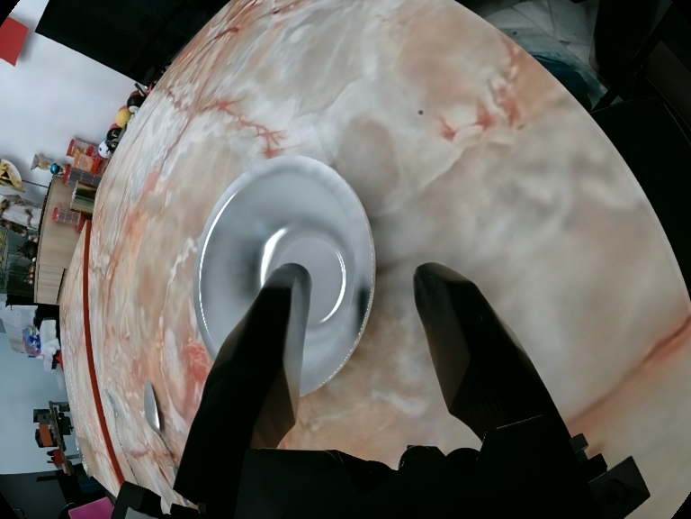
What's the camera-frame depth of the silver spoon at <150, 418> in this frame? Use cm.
25.0
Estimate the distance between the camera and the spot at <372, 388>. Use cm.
14.6
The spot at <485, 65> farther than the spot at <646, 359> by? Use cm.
5.8
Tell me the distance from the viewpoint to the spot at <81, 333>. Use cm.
57.0
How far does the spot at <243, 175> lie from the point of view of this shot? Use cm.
15.7
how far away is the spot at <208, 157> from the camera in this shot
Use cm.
26.0
